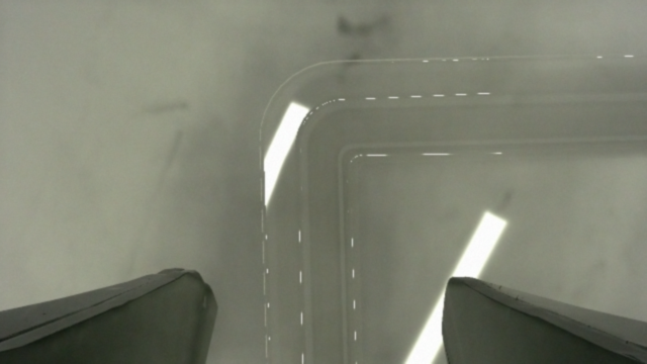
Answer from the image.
Of pixel (x=511, y=38) and pixel (x=479, y=297), nearest the camera position is pixel (x=479, y=297).
From the look of it, pixel (x=549, y=29) is 14 cm from the camera.
In camera coordinates, pixel (x=27, y=19) has a depth of 14 cm.
Of pixel (x=427, y=29) and pixel (x=160, y=299), the one nearer the lens is pixel (x=160, y=299).
The vector from pixel (x=160, y=299) to pixel (x=427, y=29) has a length of 10 cm.
Looking through the camera, pixel (x=168, y=324) is about 8 cm away.
